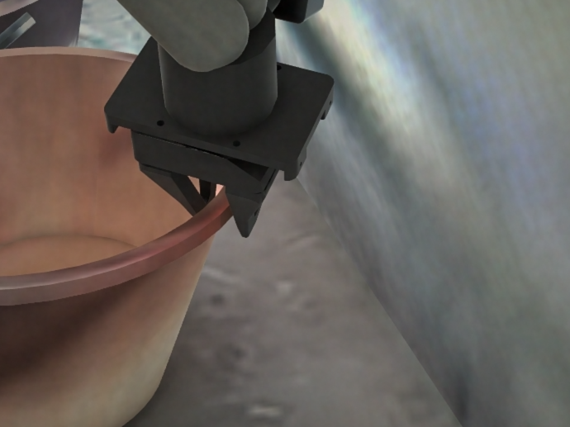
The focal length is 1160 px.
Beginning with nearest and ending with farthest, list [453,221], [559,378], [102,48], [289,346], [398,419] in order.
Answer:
1. [559,378]
2. [453,221]
3. [398,419]
4. [289,346]
5. [102,48]

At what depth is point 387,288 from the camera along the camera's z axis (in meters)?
0.781

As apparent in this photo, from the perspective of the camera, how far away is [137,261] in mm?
582

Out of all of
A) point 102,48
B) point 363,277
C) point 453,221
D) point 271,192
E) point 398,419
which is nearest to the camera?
point 453,221

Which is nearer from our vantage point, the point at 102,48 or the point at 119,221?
the point at 119,221

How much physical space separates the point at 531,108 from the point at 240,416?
29.9cm

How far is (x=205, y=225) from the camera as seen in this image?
0.608 meters

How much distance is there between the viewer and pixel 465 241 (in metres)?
0.632

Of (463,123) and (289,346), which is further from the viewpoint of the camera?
(289,346)

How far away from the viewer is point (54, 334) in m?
0.608

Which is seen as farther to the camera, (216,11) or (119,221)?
(119,221)

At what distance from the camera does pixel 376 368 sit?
75.0 cm

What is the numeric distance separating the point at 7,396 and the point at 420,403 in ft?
0.824

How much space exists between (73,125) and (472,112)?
0.303 meters

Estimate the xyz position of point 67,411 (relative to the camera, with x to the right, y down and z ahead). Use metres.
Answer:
(-0.125, 0.114, 0.671)

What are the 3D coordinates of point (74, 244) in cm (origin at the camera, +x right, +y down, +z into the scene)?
(-14.3, 2.1, 79.1)

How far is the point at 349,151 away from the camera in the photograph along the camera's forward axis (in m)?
0.788

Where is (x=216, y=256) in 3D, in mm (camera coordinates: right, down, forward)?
(-50, 32, 855)

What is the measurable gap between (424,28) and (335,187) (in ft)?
0.779

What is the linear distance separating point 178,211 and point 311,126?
206 mm

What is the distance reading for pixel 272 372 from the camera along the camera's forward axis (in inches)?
29.66

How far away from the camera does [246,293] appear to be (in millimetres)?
819

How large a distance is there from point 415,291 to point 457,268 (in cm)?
7.9
